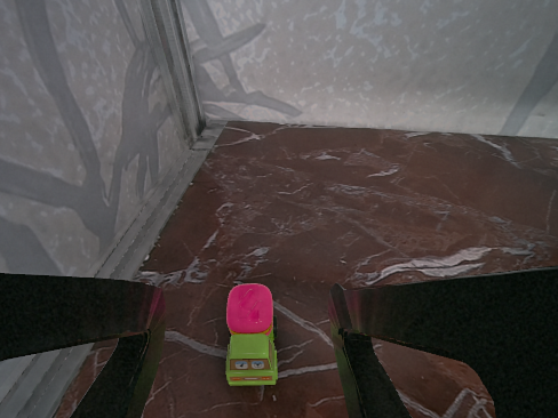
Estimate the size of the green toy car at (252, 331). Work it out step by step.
Physical size ≈ 5.4 cm
Endpoints: (252, 283), (252, 384)
Size in pixels = 384 − 283 = 101 px
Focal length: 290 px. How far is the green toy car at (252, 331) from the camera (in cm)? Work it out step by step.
Depth = focal length × physical size ÷ size in pixels = 290 × 5.4 ÷ 101 = 15.5 cm
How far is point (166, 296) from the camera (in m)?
0.208
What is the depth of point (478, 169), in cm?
27.7
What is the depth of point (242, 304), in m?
0.158
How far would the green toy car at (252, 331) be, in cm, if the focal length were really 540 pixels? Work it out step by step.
Depth = focal length × physical size ÷ size in pixels = 540 × 5.4 ÷ 101 = 28.9 cm
